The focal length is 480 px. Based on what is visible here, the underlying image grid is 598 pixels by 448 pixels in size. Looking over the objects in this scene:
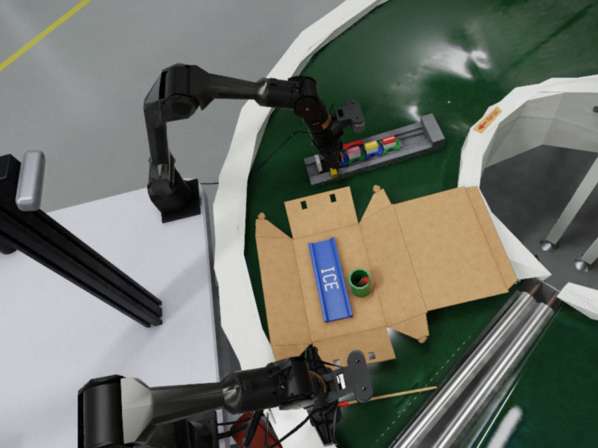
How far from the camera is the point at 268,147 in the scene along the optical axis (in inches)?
50.55

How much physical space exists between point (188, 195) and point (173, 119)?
12.98 inches

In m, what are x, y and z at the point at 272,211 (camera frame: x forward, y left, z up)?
(1.188, 0.067, 0.032)

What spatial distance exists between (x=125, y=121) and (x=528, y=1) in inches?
78.98

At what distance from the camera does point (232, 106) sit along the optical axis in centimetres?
249.2

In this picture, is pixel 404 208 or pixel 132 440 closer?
pixel 132 440

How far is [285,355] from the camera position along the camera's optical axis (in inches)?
38.33

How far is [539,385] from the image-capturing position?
0.905m

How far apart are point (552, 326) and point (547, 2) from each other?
936 millimetres

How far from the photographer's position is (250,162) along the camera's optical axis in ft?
4.021

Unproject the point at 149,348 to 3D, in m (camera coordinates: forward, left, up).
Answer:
(1.101, 0.346, -0.288)

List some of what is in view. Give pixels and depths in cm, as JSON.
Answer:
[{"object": "blue slab", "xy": [327, 257], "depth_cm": 109.0}, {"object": "long grey track", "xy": [425, 136], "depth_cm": 120.1}]

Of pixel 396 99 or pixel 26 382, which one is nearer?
pixel 26 382

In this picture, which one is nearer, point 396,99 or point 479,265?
point 479,265

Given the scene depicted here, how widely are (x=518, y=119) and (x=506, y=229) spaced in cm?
37.2

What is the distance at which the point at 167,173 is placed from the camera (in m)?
1.110

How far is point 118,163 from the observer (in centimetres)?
244.5

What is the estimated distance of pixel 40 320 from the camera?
3.888 feet
